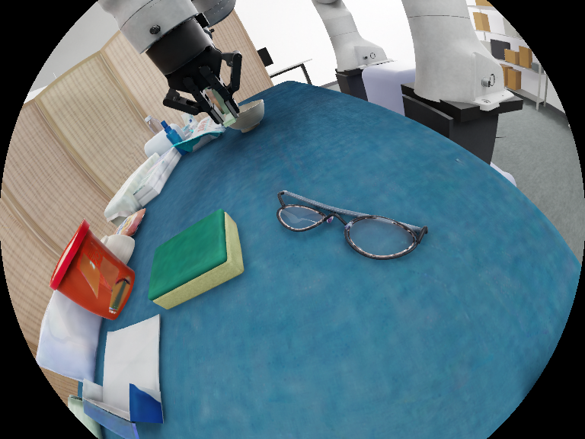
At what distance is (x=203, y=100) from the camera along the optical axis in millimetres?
236

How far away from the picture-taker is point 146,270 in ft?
0.790

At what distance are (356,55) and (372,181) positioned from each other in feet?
2.041

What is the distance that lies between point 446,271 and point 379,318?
0.180 feet

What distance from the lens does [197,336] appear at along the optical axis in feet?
0.465

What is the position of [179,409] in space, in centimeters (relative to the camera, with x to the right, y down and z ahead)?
(-9.4, 15.8, 9.5)

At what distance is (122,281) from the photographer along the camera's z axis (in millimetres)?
214

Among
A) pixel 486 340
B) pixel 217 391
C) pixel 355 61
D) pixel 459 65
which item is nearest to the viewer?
pixel 486 340

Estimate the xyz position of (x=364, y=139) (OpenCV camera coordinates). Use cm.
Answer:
(9.5, -10.6, 24.0)

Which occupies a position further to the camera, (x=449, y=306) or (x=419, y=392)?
(x=449, y=306)

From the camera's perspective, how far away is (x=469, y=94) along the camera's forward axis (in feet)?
0.564

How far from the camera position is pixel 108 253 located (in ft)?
0.691

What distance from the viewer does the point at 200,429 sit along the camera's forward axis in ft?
0.265

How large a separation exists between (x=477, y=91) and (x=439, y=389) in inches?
14.41

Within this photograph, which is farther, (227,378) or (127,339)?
(127,339)

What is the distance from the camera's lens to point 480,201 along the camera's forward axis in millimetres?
118

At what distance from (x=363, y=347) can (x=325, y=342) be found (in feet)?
0.079
